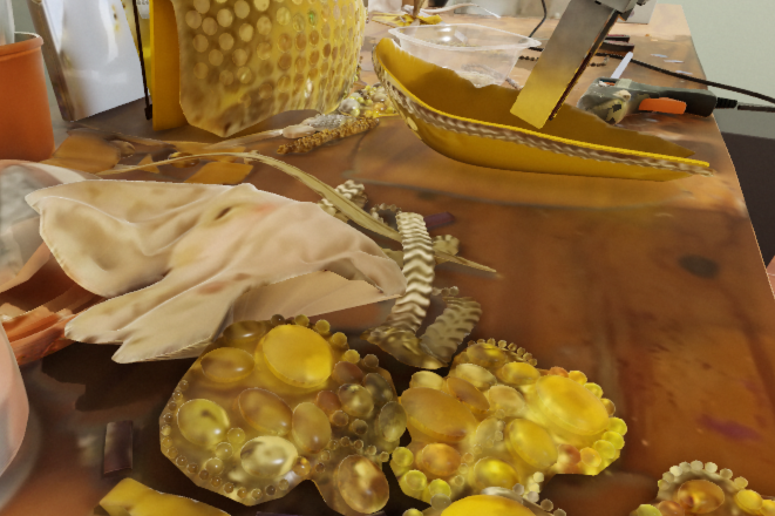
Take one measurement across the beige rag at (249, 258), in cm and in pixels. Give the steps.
Physical size ≈ 13.1 cm
Edges: (66, 274), (380, 248)
Size in pixels = √((380 - 66)² + (274 - 248)²) = 315 px
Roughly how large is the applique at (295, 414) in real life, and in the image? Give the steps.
Physical size ≈ 7.4 cm
Edges: (177, 385), (399, 440)
Size in pixels = √((399 - 177)² + (440 - 385)²) = 229 px
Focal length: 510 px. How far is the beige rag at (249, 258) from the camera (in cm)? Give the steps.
Depth = focal length · physical size / size in pixels = 510 · 13.1 / 315 = 21.2 cm
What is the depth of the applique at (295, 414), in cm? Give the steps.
Depth = focal length · physical size / size in pixels = 510 · 7.4 / 229 = 16.5 cm
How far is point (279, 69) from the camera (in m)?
0.370
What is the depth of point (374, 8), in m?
0.940
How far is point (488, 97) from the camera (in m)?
0.398
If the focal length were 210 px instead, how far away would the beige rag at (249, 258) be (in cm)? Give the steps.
Depth = focal length · physical size / size in pixels = 210 · 13.1 / 315 = 8.7 cm
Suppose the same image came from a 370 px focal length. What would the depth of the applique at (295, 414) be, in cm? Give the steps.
Depth = focal length · physical size / size in pixels = 370 · 7.4 / 229 = 12.0 cm
